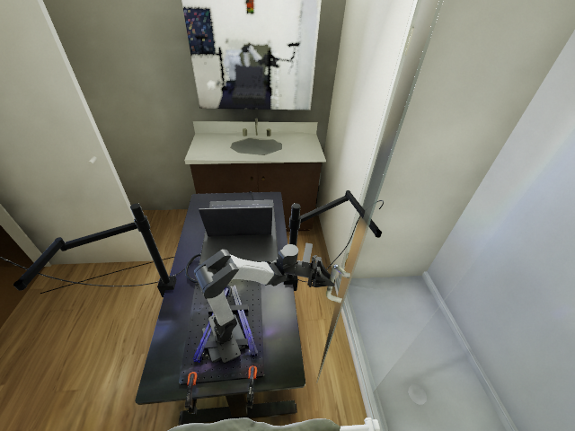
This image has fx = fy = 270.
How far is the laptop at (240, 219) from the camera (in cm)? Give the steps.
Physical size ~ 32.9 cm
Edges: (202, 221), (272, 218)
Size in the image = sqrt((272 - 202)**2 + (221 - 218)**2) = 70 px
Distance from the camera = focal length * physical size / size in the image = 270 * 32.9 / 70 = 126.9 cm
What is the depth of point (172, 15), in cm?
179.2
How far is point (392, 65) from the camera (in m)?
1.208
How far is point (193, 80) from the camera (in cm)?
205.6
